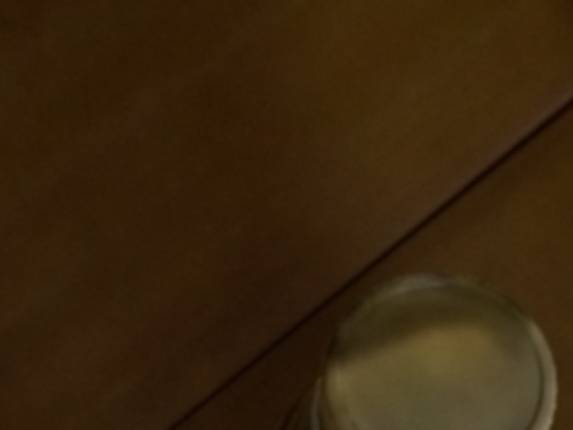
> The point at x=182, y=90 — depth in centimeters? No need to be exact.
47 cm
> The point at x=401, y=160 — depth in centimeters? No need to be exact.
46 cm
> The point at x=365, y=84 — depth in centimeters? No need to be exact.
47 cm
> The point at x=559, y=137 — depth in centimeters? No need to be exact.
46 cm
